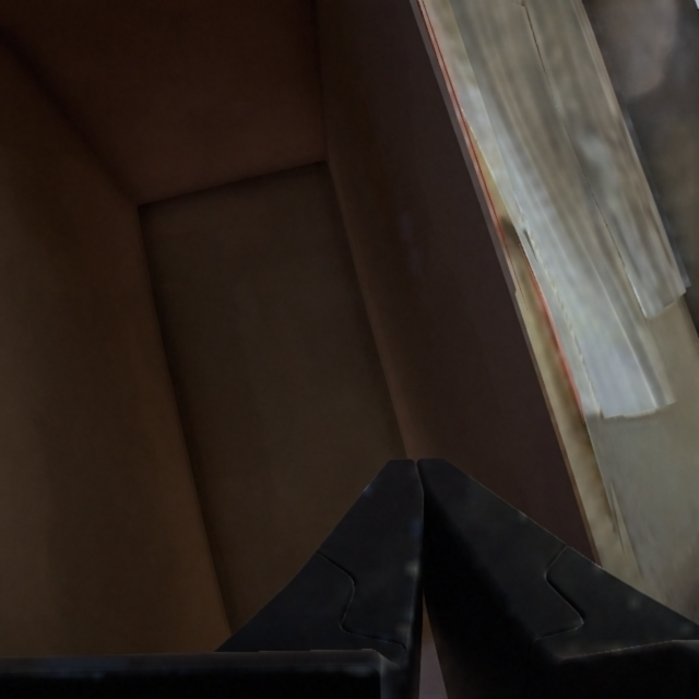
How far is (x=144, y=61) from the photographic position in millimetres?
245

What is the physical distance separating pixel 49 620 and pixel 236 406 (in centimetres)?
18.4

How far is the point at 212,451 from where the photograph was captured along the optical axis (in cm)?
32.3

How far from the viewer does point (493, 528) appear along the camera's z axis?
3.15 inches

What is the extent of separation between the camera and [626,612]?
0.06 m

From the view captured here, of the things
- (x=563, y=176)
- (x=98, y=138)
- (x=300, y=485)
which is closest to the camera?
(x=563, y=176)

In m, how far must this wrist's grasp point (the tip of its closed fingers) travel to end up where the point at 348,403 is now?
0.22

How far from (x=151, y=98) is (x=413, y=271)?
0.461 feet

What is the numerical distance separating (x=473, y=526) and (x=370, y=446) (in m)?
0.24

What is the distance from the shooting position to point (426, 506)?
3.69 inches

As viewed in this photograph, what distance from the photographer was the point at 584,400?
11.3 centimetres

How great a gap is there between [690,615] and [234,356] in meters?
0.24

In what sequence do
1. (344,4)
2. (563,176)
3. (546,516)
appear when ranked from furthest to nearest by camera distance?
(344,4)
(563,176)
(546,516)

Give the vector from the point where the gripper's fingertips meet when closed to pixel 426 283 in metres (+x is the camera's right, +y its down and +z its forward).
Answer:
(0.009, -0.038, 0.064)

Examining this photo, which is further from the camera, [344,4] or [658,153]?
[658,153]

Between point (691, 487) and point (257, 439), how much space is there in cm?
21.1

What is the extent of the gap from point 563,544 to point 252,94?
0.24 meters

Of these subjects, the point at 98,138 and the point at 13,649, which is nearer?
the point at 13,649

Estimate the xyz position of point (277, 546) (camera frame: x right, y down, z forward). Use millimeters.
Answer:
(-31, 86, 316)

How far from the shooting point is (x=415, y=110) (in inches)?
5.56

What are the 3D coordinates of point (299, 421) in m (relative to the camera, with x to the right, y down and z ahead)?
(-0.022, 0.032, 0.326)

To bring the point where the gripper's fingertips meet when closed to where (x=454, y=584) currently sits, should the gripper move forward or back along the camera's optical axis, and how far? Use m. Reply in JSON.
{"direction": "back", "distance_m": 0.029}

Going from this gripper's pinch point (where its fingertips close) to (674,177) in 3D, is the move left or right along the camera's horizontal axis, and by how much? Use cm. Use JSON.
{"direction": "right", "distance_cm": 8.2}

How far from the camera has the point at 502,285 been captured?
120 millimetres

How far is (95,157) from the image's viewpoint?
0.950 ft

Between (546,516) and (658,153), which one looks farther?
(658,153)

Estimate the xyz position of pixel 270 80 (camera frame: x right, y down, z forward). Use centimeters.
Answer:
(-3.0, -10.2, 27.4)
